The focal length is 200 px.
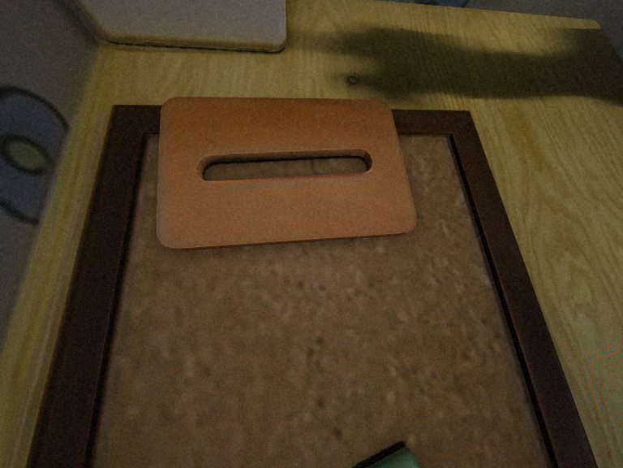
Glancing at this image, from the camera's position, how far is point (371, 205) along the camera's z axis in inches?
5.55

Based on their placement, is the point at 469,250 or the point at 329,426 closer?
the point at 329,426

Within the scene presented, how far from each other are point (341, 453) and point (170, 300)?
0.433 feet

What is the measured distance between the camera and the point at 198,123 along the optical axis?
5.63 inches

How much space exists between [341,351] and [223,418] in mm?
74

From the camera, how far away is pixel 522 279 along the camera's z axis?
0.14 meters

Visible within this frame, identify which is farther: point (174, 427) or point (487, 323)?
point (487, 323)

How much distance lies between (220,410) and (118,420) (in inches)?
2.04

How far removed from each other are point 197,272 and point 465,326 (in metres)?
0.18

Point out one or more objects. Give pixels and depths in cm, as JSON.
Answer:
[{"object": "wooden lid", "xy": [238, 132], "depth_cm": 14.4}]

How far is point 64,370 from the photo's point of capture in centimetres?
10.4

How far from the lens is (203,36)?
18.7 cm

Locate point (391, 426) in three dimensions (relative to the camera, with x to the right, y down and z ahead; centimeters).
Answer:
(4.6, 11.1, 11.4)

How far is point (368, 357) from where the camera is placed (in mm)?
123

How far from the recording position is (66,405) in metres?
0.10

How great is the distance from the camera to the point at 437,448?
0.11 m

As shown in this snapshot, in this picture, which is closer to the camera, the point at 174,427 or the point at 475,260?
the point at 174,427

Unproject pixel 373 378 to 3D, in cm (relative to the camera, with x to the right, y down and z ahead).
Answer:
(3.8, 8.8, 12.0)
